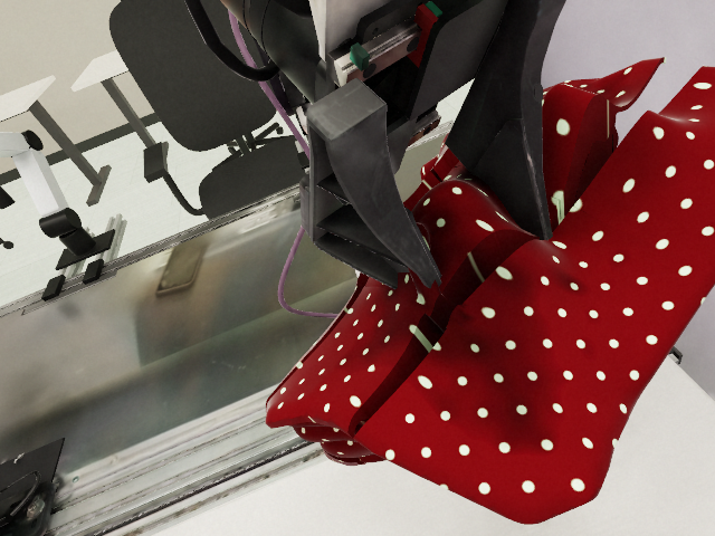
From the lens, the red polka dot cloth at [532, 377] is about 17.3 cm away.
The surface at [631, 243] lies at roughly 19.7 cm from the camera.
Out of the surface at [116, 350] and the surface at [536, 338], the one further from the camera is the surface at [116, 350].
The camera's distance to the surface at [191, 310] is greater than its distance to the surface at [377, 450] by 61.0 cm.
The distance between the camera and the surface at [82, 449] comes out to 64.3 cm.
Measured from the camera, the surface at [274, 313] is 71.9 cm away.
